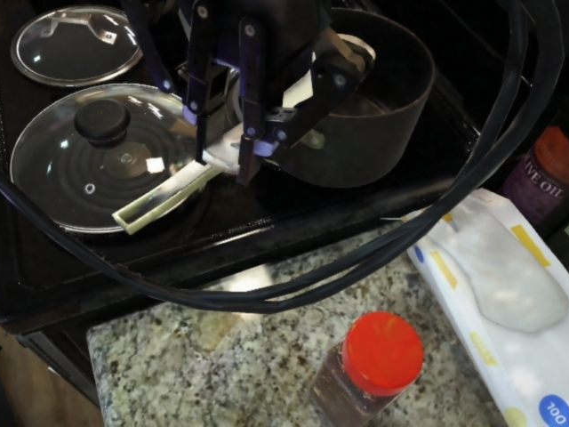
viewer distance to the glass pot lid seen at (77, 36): 0.610m
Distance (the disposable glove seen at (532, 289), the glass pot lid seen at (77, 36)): 0.625m
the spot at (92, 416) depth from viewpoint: 1.187m
